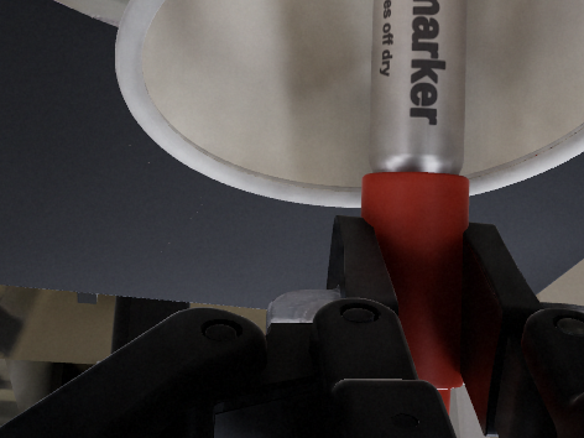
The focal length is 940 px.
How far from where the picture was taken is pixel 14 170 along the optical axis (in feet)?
1.441

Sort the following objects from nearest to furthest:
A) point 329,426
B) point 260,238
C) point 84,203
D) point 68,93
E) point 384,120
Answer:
point 329,426
point 384,120
point 68,93
point 84,203
point 260,238

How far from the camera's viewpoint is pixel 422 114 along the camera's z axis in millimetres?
162

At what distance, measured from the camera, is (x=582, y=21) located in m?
0.173

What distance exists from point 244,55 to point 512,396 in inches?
3.63

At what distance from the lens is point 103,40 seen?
351 mm

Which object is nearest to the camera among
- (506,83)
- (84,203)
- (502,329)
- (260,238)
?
(502,329)

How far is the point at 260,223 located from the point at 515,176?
1.035 feet

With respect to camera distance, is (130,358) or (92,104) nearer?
(130,358)

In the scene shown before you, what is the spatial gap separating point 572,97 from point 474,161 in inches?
0.92

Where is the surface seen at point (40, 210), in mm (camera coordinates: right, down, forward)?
(-130, -4, 478)

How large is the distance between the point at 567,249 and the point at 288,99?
0.363 meters

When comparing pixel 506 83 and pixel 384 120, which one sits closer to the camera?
pixel 384 120

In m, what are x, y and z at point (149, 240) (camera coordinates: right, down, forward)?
(-0.078, 0.012, 0.511)

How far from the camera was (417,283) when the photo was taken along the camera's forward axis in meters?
0.160

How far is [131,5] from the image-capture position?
136mm

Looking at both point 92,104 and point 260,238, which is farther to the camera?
point 260,238

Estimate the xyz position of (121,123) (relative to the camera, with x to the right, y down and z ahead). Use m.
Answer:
(-0.074, -0.042, 0.403)

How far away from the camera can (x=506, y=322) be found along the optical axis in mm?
138

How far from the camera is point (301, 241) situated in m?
0.513

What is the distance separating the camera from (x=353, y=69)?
20.2 cm
